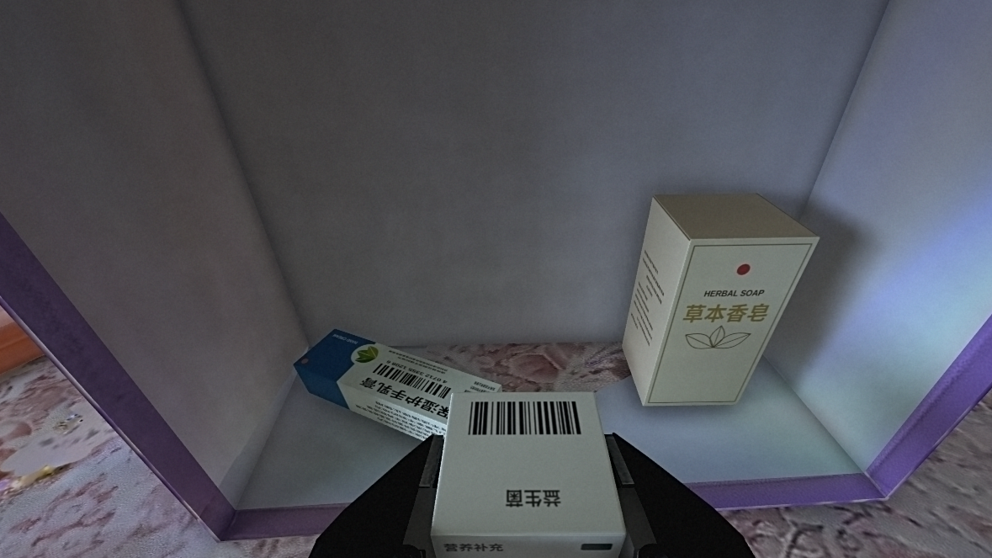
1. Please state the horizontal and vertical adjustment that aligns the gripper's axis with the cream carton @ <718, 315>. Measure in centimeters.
Right 8.9 cm / up 2.6 cm.
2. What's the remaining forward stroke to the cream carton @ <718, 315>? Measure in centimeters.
7.4 cm.
